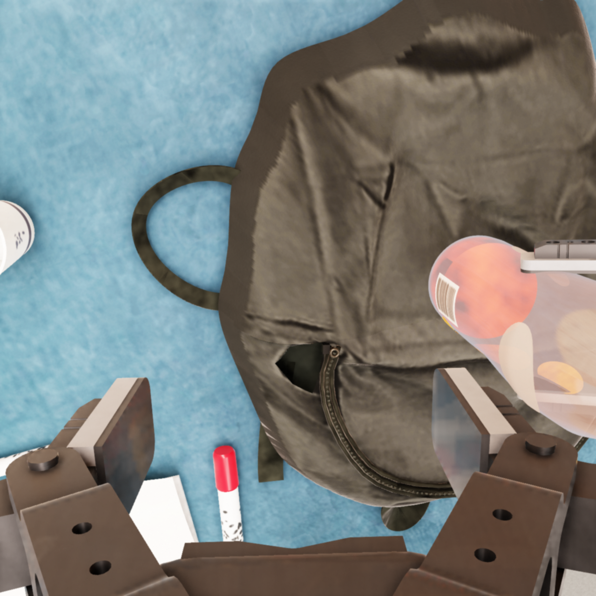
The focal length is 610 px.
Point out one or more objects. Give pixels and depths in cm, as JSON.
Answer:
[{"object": "white marker", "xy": [225, 480], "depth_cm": 57.9}]

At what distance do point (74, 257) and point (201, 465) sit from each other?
0.768 ft

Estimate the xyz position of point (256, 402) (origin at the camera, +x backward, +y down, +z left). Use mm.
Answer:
(-559, 96, 38)

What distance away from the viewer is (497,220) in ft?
1.67

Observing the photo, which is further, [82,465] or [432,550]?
[82,465]

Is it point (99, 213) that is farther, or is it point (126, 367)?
point (126, 367)

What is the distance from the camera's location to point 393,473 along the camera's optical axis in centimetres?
55.2

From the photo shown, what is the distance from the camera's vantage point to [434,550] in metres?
0.07

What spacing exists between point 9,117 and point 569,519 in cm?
53.6

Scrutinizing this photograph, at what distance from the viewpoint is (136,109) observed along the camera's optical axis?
516 millimetres

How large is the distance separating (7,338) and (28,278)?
6.1 centimetres

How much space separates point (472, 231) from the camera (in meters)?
0.50

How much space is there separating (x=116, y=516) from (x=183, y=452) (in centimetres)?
53.5

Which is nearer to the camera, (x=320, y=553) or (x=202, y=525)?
(x=320, y=553)

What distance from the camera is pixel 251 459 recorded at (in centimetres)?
60.1

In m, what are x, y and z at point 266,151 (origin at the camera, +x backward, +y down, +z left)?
(-0.501, -0.121, 0.026)

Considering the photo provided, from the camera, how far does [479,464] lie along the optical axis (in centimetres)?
11.4

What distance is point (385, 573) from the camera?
78mm
